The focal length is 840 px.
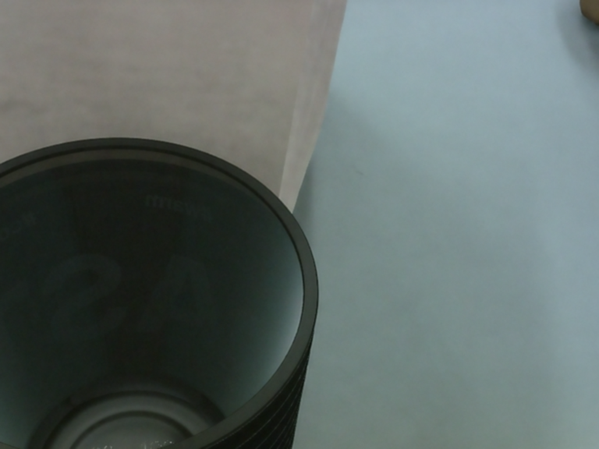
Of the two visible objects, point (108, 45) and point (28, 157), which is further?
point (108, 45)

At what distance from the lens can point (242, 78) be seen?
232 millimetres

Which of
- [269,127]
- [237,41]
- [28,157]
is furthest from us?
[269,127]

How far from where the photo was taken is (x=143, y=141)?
20.8 centimetres

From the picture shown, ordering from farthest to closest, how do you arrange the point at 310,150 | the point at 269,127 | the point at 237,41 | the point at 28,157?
the point at 310,150
the point at 269,127
the point at 237,41
the point at 28,157

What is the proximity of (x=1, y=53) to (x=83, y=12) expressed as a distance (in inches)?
1.25

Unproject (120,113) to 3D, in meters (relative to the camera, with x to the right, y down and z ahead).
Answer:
(-0.052, -0.032, 0.245)

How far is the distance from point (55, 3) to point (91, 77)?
0.023m

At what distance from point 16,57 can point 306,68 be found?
3.23 inches

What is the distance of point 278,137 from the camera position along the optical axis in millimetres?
248

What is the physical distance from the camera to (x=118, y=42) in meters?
0.228

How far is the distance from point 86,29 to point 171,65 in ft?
0.079

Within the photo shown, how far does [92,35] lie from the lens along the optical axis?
0.227m

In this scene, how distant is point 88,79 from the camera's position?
0.238 metres

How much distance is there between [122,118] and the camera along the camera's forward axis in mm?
247

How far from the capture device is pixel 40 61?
23.6cm

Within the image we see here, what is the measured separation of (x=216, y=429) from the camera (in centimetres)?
15.8

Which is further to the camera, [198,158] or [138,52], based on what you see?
[138,52]

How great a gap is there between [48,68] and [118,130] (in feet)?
0.087

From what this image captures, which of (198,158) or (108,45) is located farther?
(108,45)

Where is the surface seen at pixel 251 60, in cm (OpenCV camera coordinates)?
(-1.3, -4.4, 22.7)

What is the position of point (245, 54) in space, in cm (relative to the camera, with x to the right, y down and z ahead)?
(-1.5, -4.6, 22.6)
